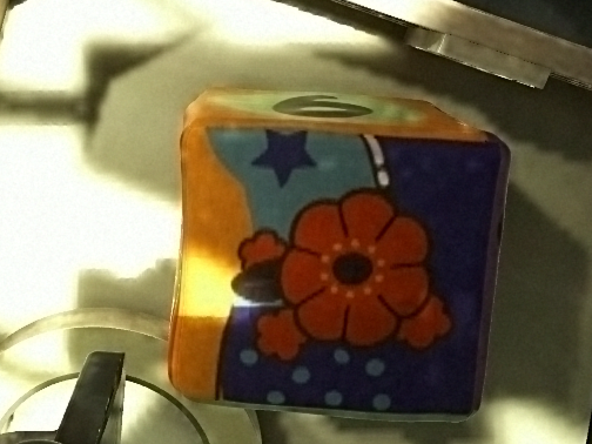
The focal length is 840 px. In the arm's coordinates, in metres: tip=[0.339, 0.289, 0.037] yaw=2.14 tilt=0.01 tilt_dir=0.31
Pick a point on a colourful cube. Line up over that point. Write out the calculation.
Colourful cube: at (354, 228)
Where the gripper would land: (320, 305)
Offset right in the image ≈ 0.006 m
Offset up in the image ≈ 0.021 m
Image right, in the arm's axes = (cos(yaw), sin(yaw)) = (cos(2.14), sin(2.14)) = (-0.539, 0.842)
Image up, in the arm's axes = (-sin(yaw), cos(yaw)) = (-0.842, -0.539)
Move = offset right * image right + offset up * image up = 0.006 * (-0.539, 0.842) + 0.021 * (-0.842, -0.539) = (-0.021, -0.006) m
New position = tip + move = (0.339, 0.289) + (-0.021, -0.006) = (0.318, 0.283) m
Distance to move = sqrt((-0.021)^2 + (-0.006)^2) = 0.022 m
Lined up before the move (within 0.02 m)? 0.022 >= 0.02, so no
